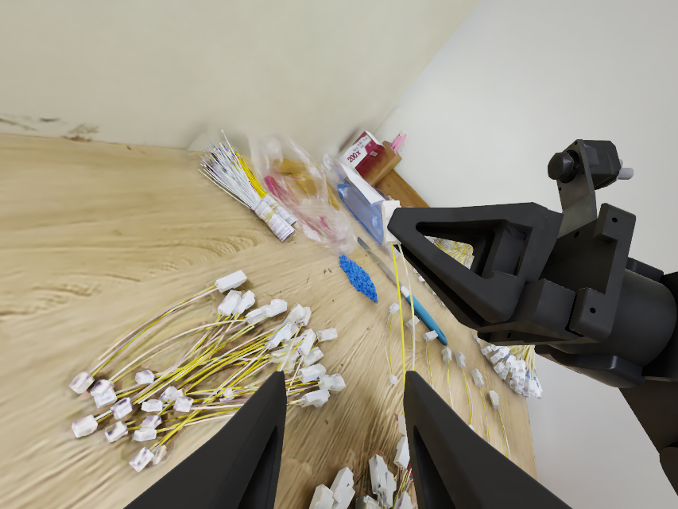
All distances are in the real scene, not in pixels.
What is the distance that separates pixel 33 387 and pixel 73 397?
0.018 meters

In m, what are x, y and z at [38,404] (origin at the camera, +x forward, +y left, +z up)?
(0.170, 0.150, -0.075)

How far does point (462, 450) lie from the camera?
6.3 centimetres

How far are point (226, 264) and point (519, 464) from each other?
1.443 feet

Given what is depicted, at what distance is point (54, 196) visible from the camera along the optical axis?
0.256m

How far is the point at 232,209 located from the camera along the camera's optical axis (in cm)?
39.9

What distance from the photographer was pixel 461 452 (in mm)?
63

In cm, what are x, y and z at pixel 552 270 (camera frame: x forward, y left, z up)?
(19.1, -12.1, -0.9)

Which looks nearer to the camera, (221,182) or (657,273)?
(657,273)

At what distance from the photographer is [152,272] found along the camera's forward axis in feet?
0.874

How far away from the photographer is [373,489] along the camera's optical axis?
257mm

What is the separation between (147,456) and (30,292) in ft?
0.395

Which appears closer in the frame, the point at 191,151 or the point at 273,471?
the point at 273,471

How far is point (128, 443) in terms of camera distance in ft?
0.599

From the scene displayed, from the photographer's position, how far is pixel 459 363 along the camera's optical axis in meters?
0.506

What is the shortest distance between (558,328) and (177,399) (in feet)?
0.668

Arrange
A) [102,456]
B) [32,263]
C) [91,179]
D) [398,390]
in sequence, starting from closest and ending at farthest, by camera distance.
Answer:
[102,456] < [32,263] < [91,179] < [398,390]

